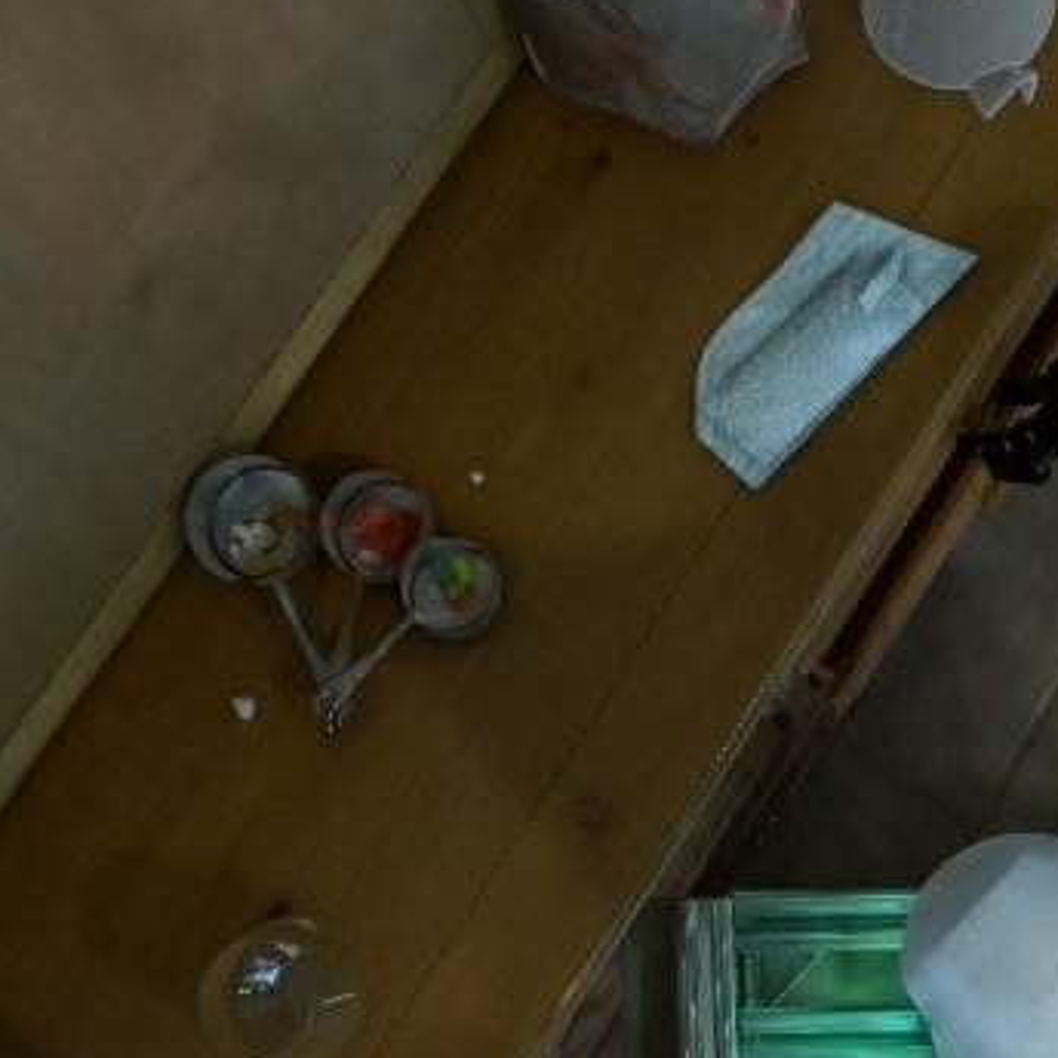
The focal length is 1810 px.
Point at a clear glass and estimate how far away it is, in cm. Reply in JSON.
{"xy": [262, 976], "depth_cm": 114.5}
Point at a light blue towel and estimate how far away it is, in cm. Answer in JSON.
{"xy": [810, 336], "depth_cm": 118.5}
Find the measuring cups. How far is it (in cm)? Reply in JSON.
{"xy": [207, 521], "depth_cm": 123.1}
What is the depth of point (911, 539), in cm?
186.5
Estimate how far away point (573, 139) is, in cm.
126.9
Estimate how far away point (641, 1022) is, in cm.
121.4
